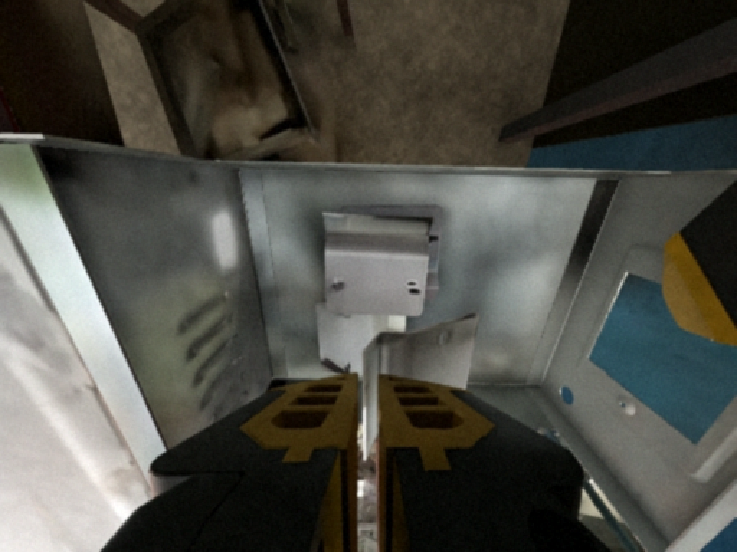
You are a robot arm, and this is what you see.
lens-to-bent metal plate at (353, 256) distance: 0.136 metres
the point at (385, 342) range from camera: 0.095 metres
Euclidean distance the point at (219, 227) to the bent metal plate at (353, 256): 0.069 metres
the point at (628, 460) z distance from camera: 0.120 metres
